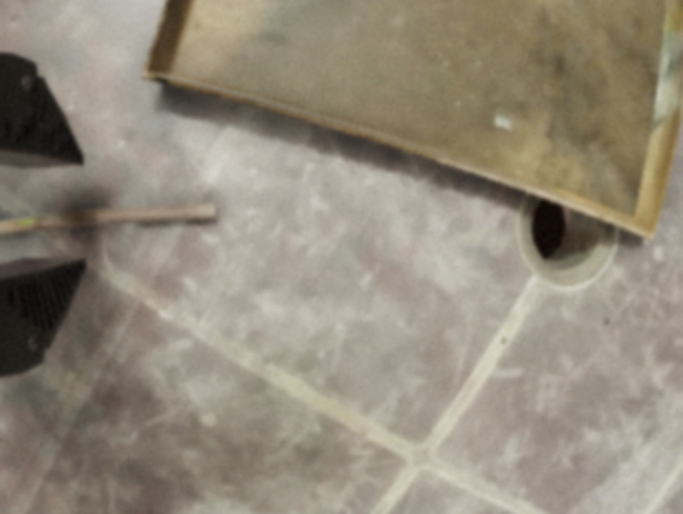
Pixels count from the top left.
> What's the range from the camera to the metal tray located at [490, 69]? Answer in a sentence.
The depth is 22.8cm.
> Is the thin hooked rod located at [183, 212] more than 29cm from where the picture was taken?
no
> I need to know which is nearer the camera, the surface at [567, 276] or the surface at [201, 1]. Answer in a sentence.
The surface at [201, 1] sits closer.
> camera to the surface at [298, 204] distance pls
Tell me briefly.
About 22.9cm from the camera.
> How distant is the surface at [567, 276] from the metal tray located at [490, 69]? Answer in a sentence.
I get 10.3cm.
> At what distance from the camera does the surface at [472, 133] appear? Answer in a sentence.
Its depth is about 22.9cm.
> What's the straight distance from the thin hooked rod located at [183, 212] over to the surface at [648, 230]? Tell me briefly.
About 21.3cm apart.
